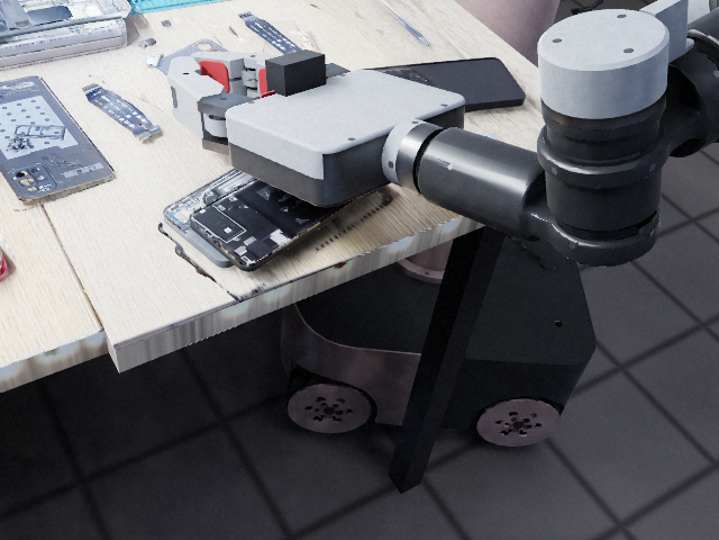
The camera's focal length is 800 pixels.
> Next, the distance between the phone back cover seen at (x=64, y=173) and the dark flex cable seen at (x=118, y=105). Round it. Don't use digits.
Ten centimetres.
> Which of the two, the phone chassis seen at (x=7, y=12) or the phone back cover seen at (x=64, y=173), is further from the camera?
The phone chassis.
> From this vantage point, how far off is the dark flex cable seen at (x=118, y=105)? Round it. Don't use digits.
Seventy centimetres.
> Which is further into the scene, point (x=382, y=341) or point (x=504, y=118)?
Point (x=382, y=341).
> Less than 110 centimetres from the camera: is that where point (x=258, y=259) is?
Yes.
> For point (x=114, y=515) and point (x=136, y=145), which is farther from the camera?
Point (x=114, y=515).
